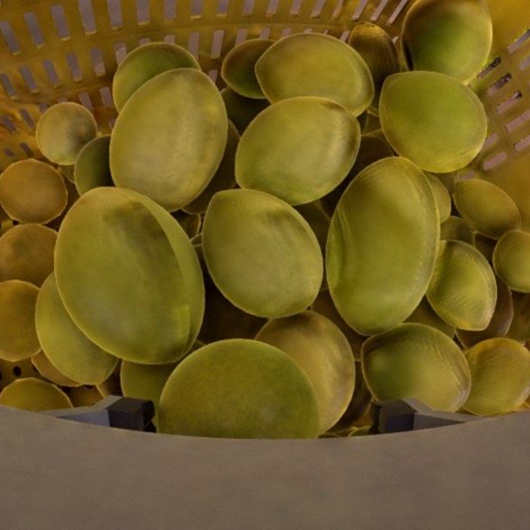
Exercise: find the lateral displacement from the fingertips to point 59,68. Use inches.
5.0 inches left.
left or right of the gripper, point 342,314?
Right.
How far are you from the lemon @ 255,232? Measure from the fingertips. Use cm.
6.7 centimeters.
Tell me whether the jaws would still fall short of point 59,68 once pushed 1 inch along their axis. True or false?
True.
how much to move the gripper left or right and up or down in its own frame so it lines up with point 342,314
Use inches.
1.4 inches right, 1.3 inches up.
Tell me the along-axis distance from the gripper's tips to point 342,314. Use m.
0.051 meters.
